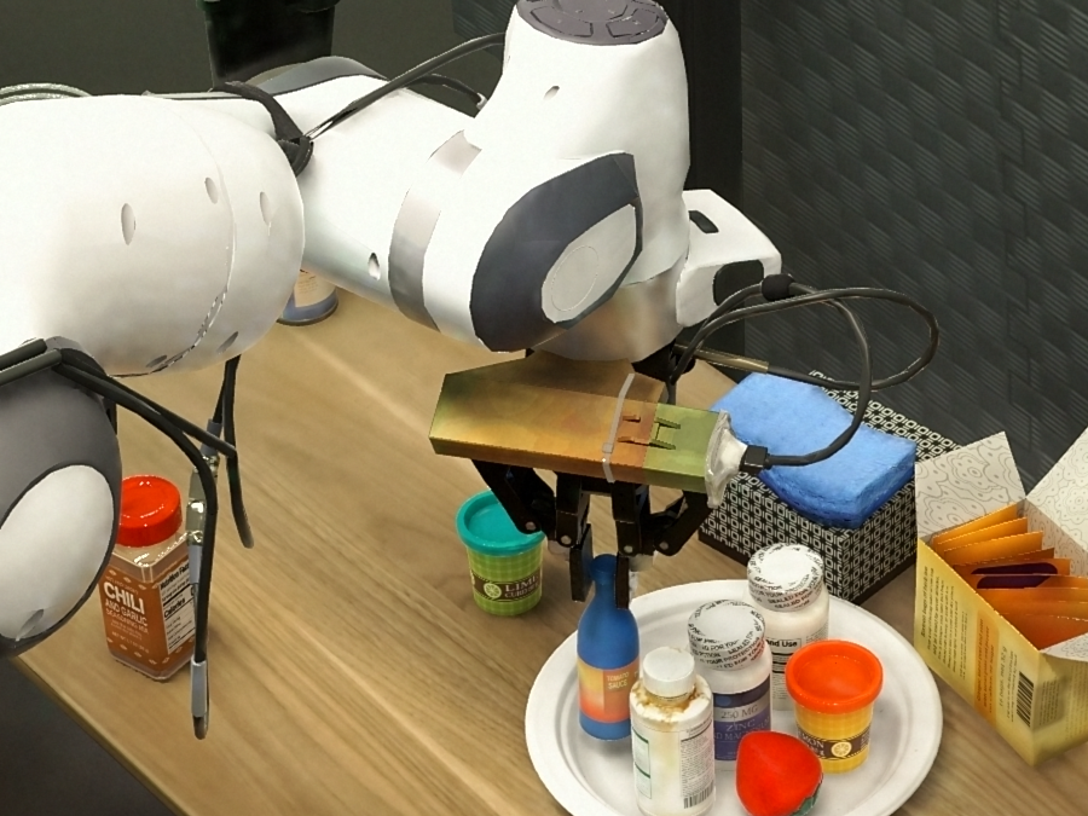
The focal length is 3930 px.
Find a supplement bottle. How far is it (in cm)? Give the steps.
Location: (682, 734)
Edge pixels: (633, 751), (714, 748)
Apparent span = sqrt((714 - 633)^2 + (751 - 748)^2) = 81 px
Actual span: about 4.1 cm
Distance = focal length * actual span / apparent span = 3930 * 4.1 / 81 = 198.9 cm
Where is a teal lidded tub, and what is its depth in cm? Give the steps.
Location: (521, 574)
Edge pixels: (471, 581), (541, 577)
Apparent span = sqrt((541 - 471)^2 + (581 - 577)^2) = 70 px
Actual span: about 3.8 cm
Distance = focal length * actual span / apparent span = 3930 * 3.8 / 70 = 213.3 cm
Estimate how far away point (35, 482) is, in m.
1.385
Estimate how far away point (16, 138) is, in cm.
145.2
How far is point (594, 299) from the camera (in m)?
1.762
